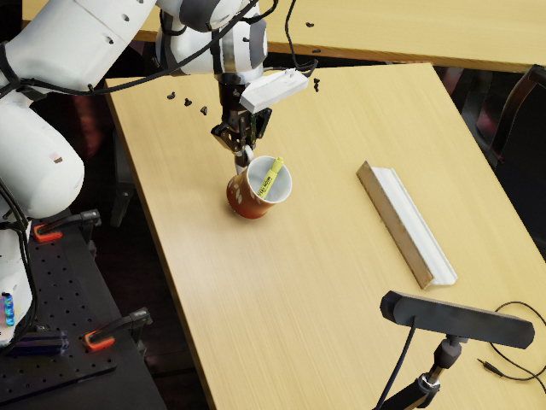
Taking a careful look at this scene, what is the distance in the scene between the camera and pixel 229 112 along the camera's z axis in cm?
205.3

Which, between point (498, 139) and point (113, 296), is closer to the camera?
point (498, 139)

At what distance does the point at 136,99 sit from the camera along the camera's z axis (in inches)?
91.18

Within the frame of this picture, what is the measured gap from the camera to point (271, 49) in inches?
100.37

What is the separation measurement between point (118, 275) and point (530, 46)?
1.162 metres

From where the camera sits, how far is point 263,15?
171.3 cm

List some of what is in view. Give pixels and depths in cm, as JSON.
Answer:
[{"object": "angled bar", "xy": [426, 255], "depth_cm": 221.7}, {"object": "black cable", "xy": [492, 368], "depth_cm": 207.9}, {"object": "yellow marker", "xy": [270, 176], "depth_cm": 212.6}]

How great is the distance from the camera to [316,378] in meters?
1.980

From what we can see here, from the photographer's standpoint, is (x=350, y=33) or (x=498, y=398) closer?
(x=498, y=398)

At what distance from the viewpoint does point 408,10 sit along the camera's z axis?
8.938 ft

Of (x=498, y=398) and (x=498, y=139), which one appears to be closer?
(x=498, y=398)

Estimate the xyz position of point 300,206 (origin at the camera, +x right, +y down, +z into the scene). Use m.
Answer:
(0.054, 0.002, 2.236)

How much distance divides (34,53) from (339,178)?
1007 mm

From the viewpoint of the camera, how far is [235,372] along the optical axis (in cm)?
194.7

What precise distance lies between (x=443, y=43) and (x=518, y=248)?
592mm

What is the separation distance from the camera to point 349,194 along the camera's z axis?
90.18 inches

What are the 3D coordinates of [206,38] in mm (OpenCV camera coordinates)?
(-107, -270, 1876)

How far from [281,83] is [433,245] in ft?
1.566
